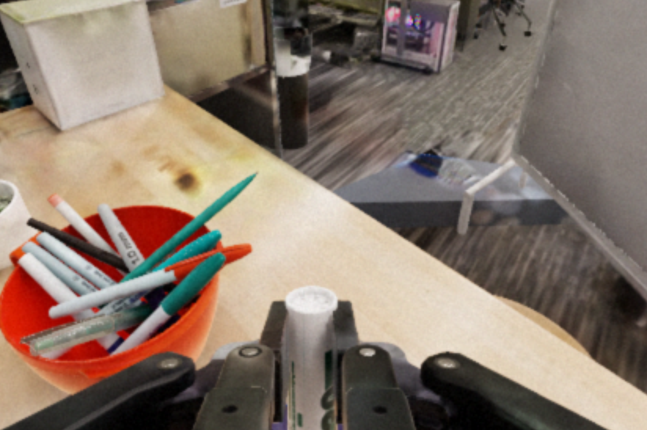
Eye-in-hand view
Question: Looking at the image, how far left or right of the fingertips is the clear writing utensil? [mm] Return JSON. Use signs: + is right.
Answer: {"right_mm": -128}

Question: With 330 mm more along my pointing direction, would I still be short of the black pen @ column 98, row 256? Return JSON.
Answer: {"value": false}

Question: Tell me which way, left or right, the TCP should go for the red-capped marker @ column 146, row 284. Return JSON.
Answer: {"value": "left"}

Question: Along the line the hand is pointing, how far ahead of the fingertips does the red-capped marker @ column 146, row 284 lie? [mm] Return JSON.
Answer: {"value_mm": 132}

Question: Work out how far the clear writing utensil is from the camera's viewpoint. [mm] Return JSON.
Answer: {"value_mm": 280}

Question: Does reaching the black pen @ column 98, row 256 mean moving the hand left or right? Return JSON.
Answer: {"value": "left"}

